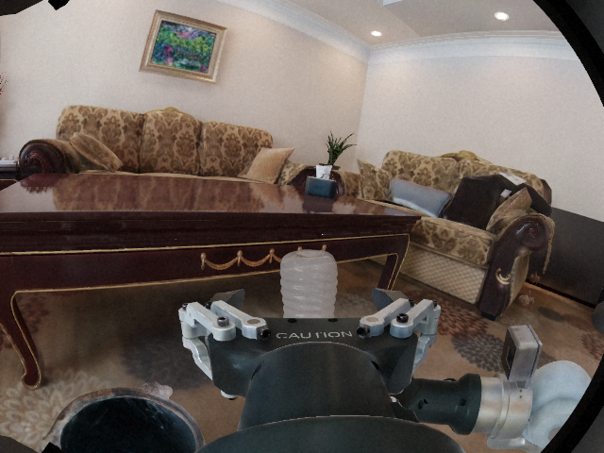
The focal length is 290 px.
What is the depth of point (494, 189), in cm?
161.8
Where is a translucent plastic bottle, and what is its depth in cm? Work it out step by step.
Position in the image: (300, 293)
Endpoints: (280, 283), (337, 283)
Span in pixels = 337 - 280 = 57 px
True span ~ 5.4 cm
Distance from the camera = focal length * true span / span in pixels = 290 * 5.4 / 57 = 27.5 cm
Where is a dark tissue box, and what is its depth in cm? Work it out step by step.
Position in the image: (318, 186)
Endpoints: (306, 185), (335, 190)
Span in pixels = sqrt((335 - 306)**2 + (190 - 185)**2) = 29 px
True span ~ 15.1 cm
Distance from the camera = focal length * true span / span in pixels = 290 * 15.1 / 29 = 151.0 cm
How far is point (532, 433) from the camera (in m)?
0.165
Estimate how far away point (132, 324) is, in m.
0.936
